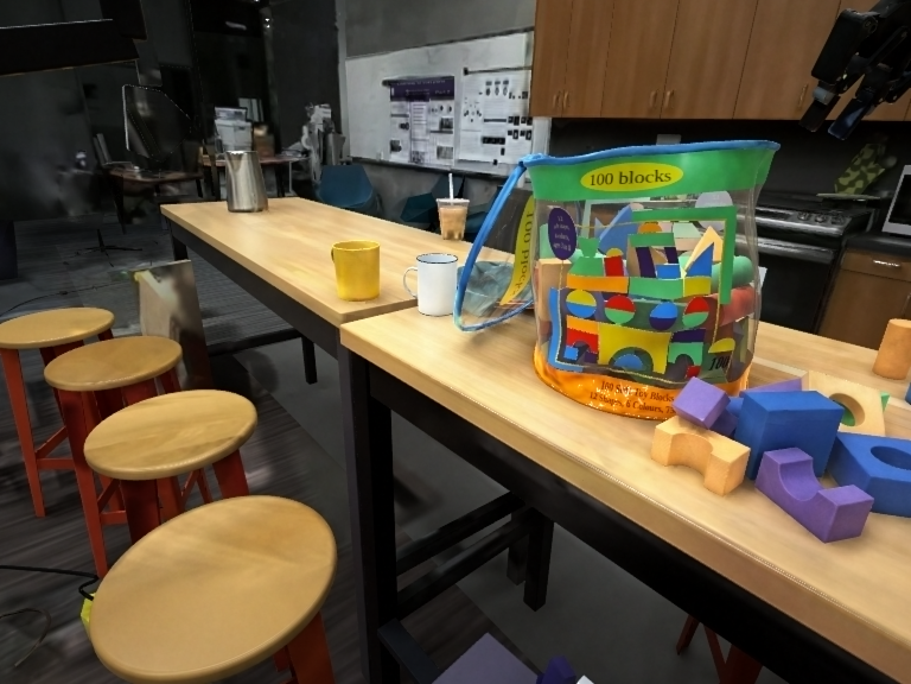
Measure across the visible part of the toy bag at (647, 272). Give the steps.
Actual span ≈ 33.0 cm
Edge pixels: (469, 252), (761, 286)
Span in the image = √((761 - 469)² + (286 - 252)²) = 294 px
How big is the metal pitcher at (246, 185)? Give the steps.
Actual span ≈ 22.1 cm
Edge pixels: (244, 151), (248, 212)
Span in the image = √((248 - 244)² + (212 - 151)²) = 61 px
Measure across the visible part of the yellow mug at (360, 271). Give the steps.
Actual span ≈ 8.1 cm
Edge pixels: (335, 271), (379, 271)
Span in the image = 379 - 335 = 44 px
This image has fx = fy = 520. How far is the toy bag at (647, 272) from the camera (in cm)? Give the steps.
Depth = focal length · actual span / span in the image = 520 · 33.0 / 294 = 58.4 cm
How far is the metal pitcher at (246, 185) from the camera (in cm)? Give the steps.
Depth = focal length · actual span / span in the image = 520 · 22.1 / 61 = 188.4 cm
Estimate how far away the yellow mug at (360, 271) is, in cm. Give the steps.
Depth = focal length · actual span / span in the image = 520 · 8.1 / 44 = 95.7 cm
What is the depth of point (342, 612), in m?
1.524
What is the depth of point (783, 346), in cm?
81.2
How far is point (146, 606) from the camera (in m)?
0.716
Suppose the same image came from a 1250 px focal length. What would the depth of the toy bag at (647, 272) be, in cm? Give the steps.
Depth = focal length · actual span / span in the image = 1250 · 33.0 / 294 = 140.3 cm
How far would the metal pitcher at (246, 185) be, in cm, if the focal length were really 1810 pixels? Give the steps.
Depth = focal length · actual span / span in the image = 1810 · 22.1 / 61 = 655.8 cm
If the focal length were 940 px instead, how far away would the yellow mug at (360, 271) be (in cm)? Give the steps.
Depth = focal length · actual span / span in the image = 940 · 8.1 / 44 = 173.0 cm
